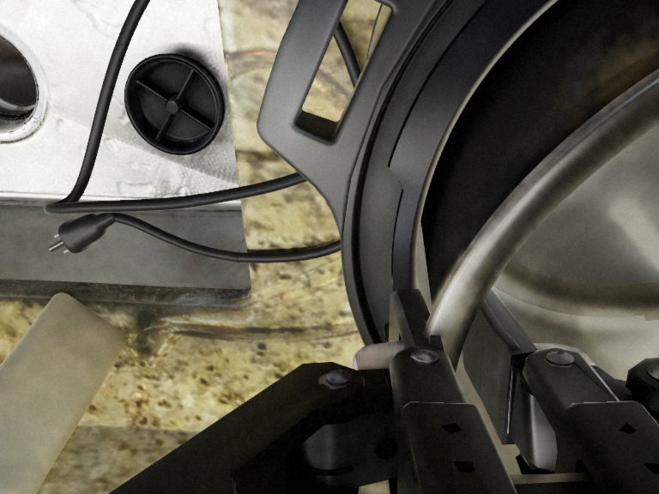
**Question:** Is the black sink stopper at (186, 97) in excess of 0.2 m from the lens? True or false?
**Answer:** True

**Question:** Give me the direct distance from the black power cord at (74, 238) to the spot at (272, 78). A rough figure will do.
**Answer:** About 0.32 m.

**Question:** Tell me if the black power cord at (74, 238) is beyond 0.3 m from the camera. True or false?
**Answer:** True

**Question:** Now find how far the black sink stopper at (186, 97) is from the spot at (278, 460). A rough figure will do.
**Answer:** Just about 0.48 m.

